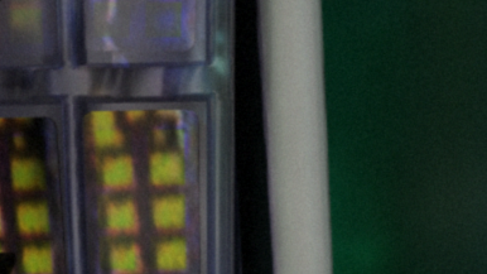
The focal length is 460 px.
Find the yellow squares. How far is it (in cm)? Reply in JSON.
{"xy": [141, 244], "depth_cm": 20.7}
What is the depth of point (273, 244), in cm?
31.7
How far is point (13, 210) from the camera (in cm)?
20.9
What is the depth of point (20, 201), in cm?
20.8
